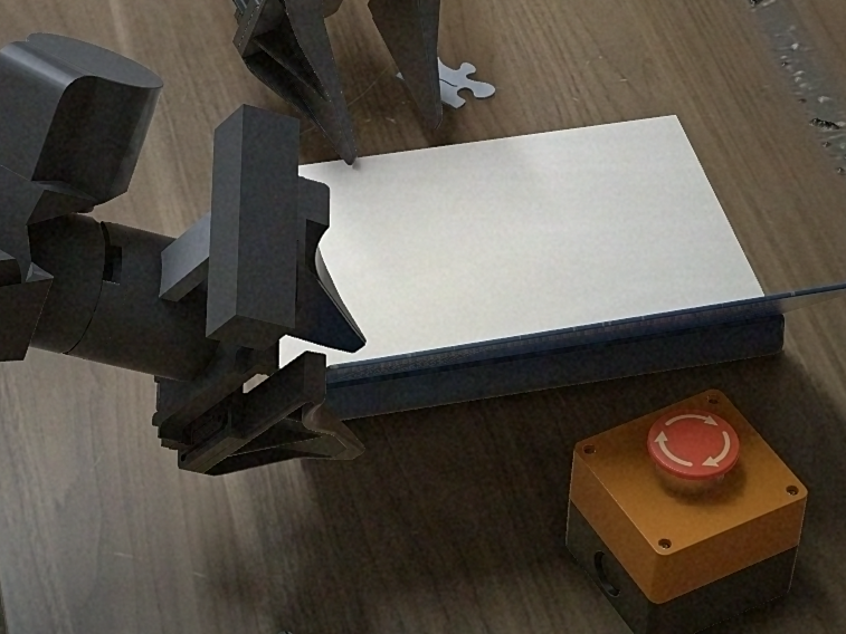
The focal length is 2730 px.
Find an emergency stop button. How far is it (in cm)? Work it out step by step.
Pixel: (646, 541)
Edge pixels: (579, 562), (791, 471)
Size in pixels = √((791 − 579)² + (562 − 471)²) = 231 px
Real size ≈ 10.4 cm
Depth = focal length × real size ÷ size in pixels = 2730 × 10.4 ÷ 231 = 122.9 cm
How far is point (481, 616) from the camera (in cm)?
118.5
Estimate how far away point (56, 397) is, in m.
1.283
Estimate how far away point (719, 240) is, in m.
1.331
